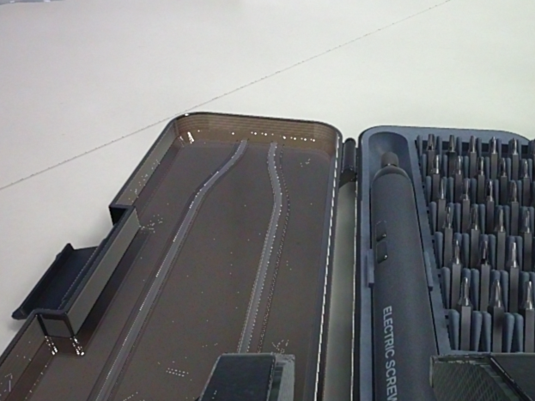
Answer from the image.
Operator: Is the dark grey electric screwdriver at column 395, row 292 less than 7 centimetres from the gripper's fingertips? Answer yes or no.
Robot: Yes
Operator: Which way to the surface at column 399, row 263 from the tool tip, left or right?
Robot: right
Operator: Where is the surface at column 471, row 166 relative to my fingertips, in my own frame? I need it in centimeters. Just the number. Use signs: + is right and down and forward.
Robot: [5.2, -3.4, 11.4]
